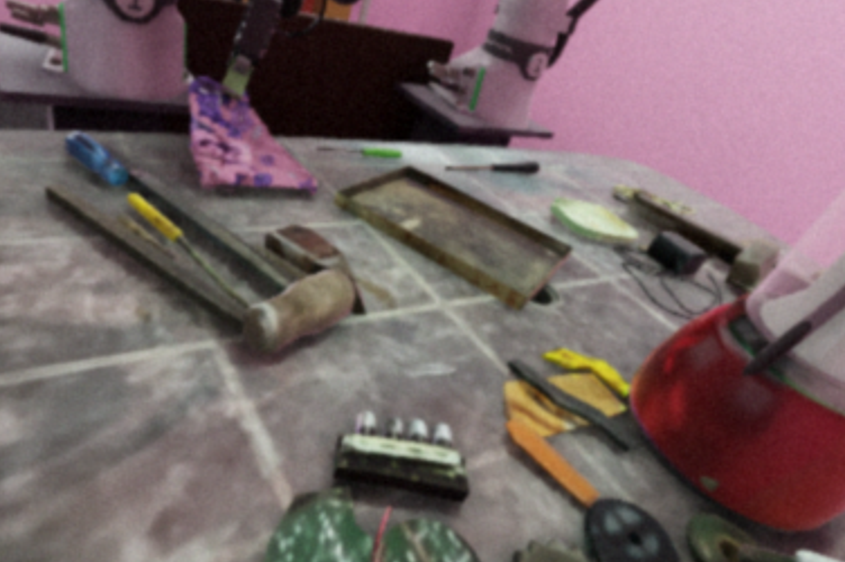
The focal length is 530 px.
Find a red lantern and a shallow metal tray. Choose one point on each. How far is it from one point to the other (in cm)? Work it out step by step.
Red lantern: at (803, 394), depth ≈ 30.6 cm
Shallow metal tray: at (455, 228), depth ≈ 59.3 cm
Difference in the image plane ≈ 19.4 cm
Depth difference = 59.3 − 30.6 = 28.7 cm
Straight-line distance = √(difference in the image plane² + depth difference²) = √(19.4² + 28.7²) = 34.6 cm
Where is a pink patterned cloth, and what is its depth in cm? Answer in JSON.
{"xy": [230, 133], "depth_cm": 55.3}
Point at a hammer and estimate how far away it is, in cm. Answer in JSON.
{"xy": [322, 304], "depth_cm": 37.0}
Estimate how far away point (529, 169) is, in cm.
80.2
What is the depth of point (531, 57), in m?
0.917
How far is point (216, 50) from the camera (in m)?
0.882
